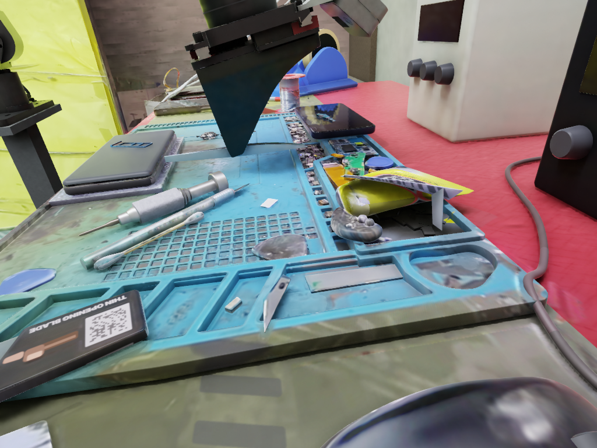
The metal pry blade at (63, 346) — depth?
136 mm

I want to know how far the printed packet at (439, 193) is from the camera.
194 mm

Is it the phone back cover at (113, 167) or pixel (538, 111) that's farther from the camera?
Pixel (538, 111)

How far is the printed packet at (439, 193) away from the metal pry blade at (63, 346)?
193 mm

Which is at a greater distance from the camera, pixel (537, 363) or pixel (587, 77)?
Pixel (587, 77)

Is it more than 400 mm from the camera to the grey precision screwdriver at (148, 207)?
No

